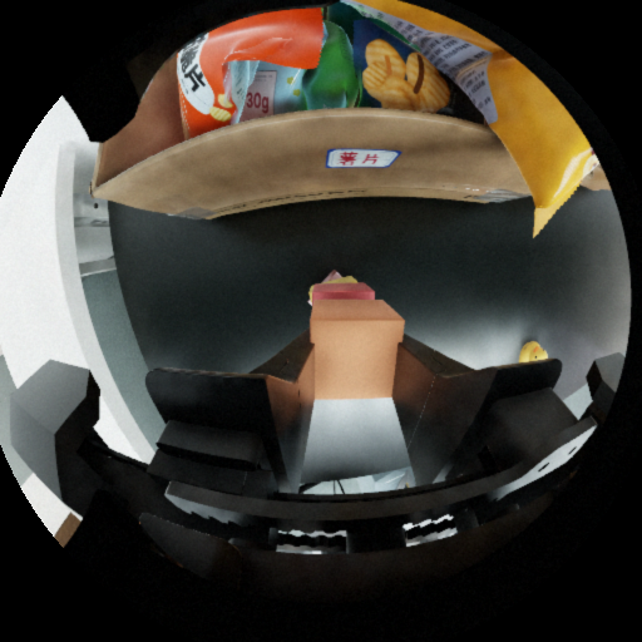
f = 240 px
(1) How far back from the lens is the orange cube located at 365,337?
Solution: 8.6 centimetres.
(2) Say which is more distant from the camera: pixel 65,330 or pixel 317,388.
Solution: Pixel 65,330.
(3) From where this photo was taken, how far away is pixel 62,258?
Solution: 15.4 centimetres.
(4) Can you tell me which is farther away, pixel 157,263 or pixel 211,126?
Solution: Pixel 157,263.
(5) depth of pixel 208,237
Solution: 21.5 centimetres.
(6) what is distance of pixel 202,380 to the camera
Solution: 3.8 centimetres.
